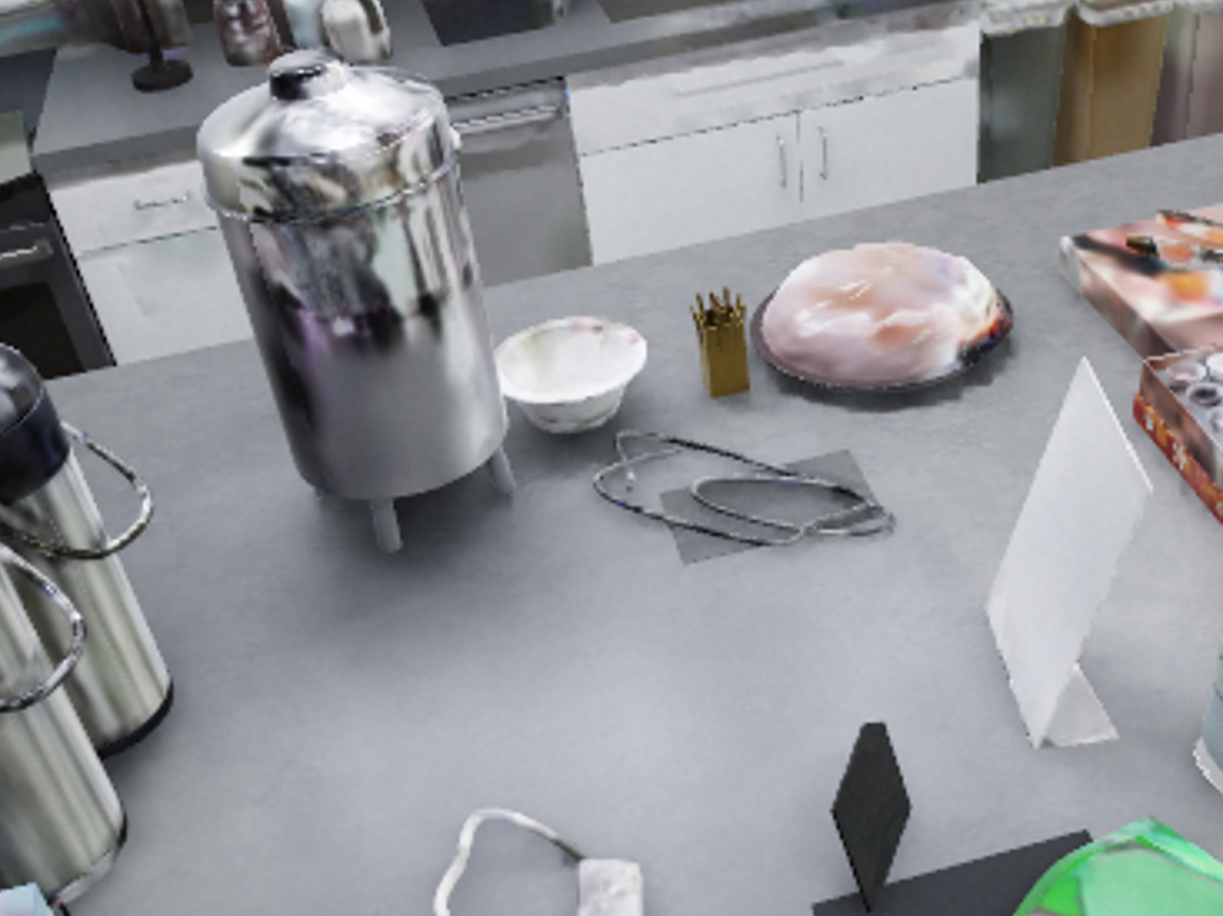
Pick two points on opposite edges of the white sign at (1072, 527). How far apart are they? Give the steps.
Physical size ≈ 30.2 cm
Opposite edges: (1042, 749), (1093, 377)
Size in the image = √((1093 - 1042)² + (749 - 377)²) = 375 px
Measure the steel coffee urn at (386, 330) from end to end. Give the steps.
Physical size ≈ 40.7 cm
Opposite edges: (292, 53), (440, 486)
Size in the image = √((440 - 292)² + (486 - 53)²) = 458 px
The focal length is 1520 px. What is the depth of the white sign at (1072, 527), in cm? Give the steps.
Depth = focal length × physical size / size in the image = 1520 × 30.2 / 375 = 122.4 cm
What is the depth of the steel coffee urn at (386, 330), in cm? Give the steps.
Depth = focal length × physical size / size in the image = 1520 × 40.7 / 458 = 135.1 cm
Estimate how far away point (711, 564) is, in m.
1.471
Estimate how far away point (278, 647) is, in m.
1.441
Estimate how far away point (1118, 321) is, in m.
1.708
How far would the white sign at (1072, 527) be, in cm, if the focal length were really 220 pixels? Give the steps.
Depth = focal length × physical size / size in the image = 220 × 30.2 / 375 = 17.7 cm
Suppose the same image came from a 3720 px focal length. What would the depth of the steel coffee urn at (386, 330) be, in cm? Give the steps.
Depth = focal length × physical size / size in the image = 3720 × 40.7 / 458 = 330.6 cm
